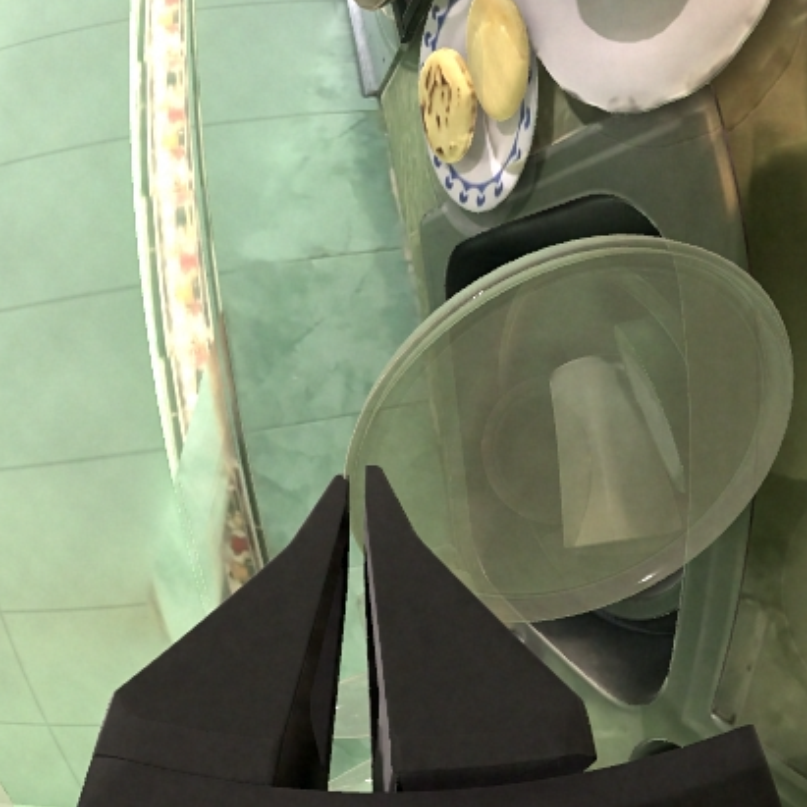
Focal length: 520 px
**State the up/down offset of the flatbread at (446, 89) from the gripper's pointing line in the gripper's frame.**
85 millimetres up

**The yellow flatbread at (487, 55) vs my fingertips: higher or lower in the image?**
higher

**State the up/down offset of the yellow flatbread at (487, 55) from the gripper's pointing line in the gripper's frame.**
112 millimetres up

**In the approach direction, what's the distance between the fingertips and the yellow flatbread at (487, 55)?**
approximately 309 millimetres

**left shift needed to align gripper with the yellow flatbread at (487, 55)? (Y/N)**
N

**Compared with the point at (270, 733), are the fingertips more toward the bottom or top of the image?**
top

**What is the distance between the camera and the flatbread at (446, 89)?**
approximately 408 millimetres

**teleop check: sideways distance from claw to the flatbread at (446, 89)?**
67 millimetres to the right

